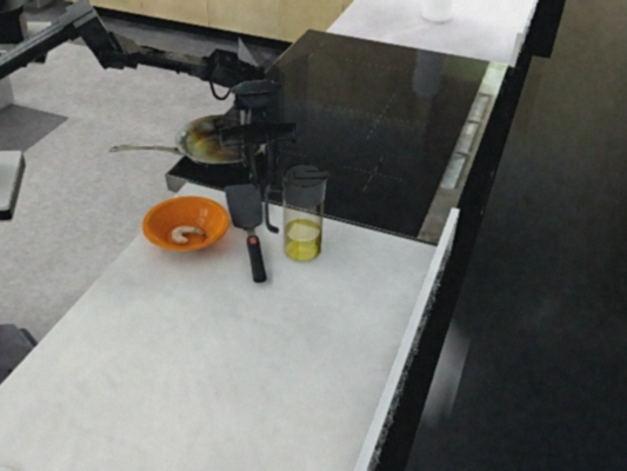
The orange bowl located at (x=184, y=209) lies at a distance from the clear oil bottle located at (x=311, y=219) of about 0.30 meters.
Between the black utensil located at (x=249, y=197) and the surface at (x=325, y=80), the one closer to the camera is the black utensil located at (x=249, y=197).
Given the clear oil bottle located at (x=311, y=219) and the surface at (x=441, y=28), the farther one from the lens is the surface at (x=441, y=28).
The depth of the orange bowl located at (x=184, y=209) is 1.39 meters.
The depth of the surface at (x=357, y=297) is 1.25 meters.
The scene depth at the surface at (x=359, y=383) is 1.09 meters.
The real-world distance between the surface at (x=109, y=234) and the surface at (x=325, y=80) is approximately 1.20 meters.
Of the surface at (x=77, y=375) and the surface at (x=109, y=234), the one farther from the camera is the surface at (x=109, y=234).
